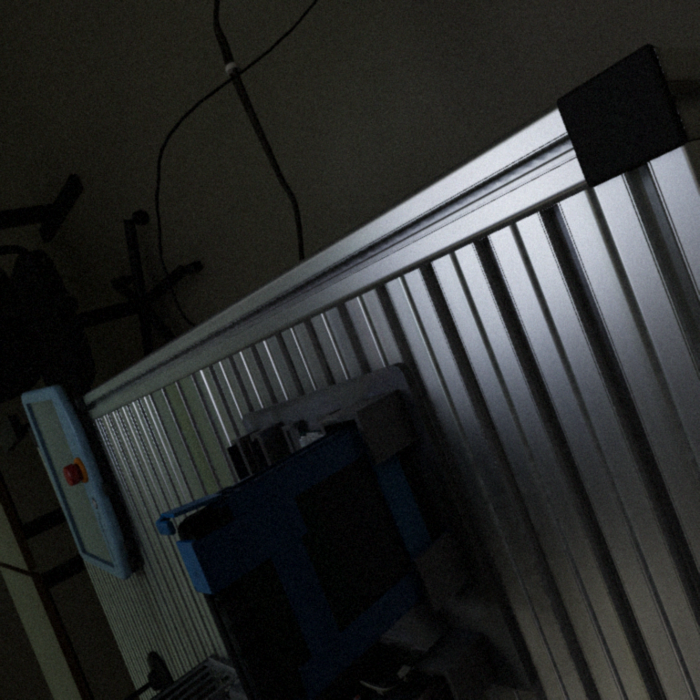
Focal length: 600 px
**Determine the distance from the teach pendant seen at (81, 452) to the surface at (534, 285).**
About 727 millimetres

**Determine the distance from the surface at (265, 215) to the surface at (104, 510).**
About 1096 millimetres

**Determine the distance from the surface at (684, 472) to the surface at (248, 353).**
About 333 millimetres

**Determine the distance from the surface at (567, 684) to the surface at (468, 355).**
About 205 millimetres

